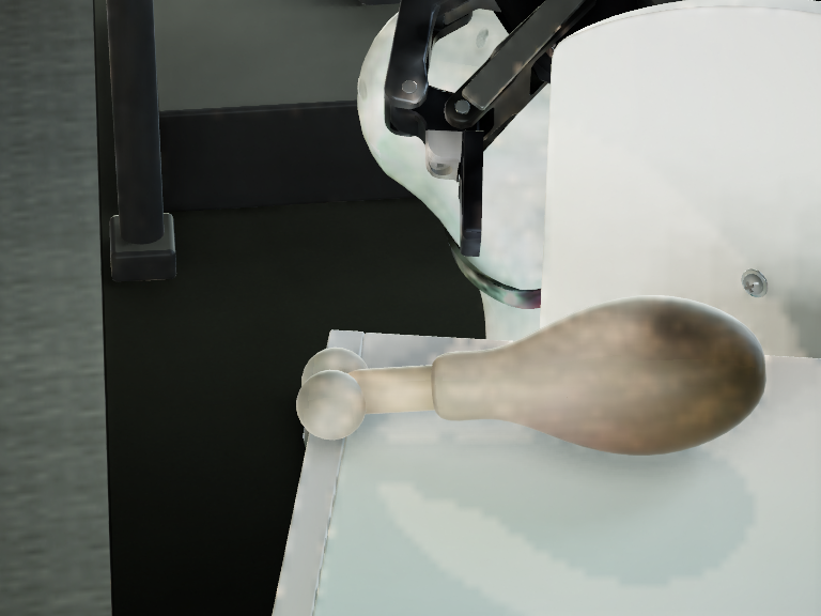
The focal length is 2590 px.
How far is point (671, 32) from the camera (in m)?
0.748
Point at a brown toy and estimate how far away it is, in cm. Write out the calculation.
Pixel: (587, 373)
Edge pixels: (302, 375), (766, 375)
Apparent size = 766 - 302 = 464 px
Physical size ~ 11.0 cm
Depth = focal length * physical size / apparent size = 2590 * 11.0 / 464 = 61.4 cm
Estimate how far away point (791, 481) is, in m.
0.616
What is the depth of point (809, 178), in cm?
73.7
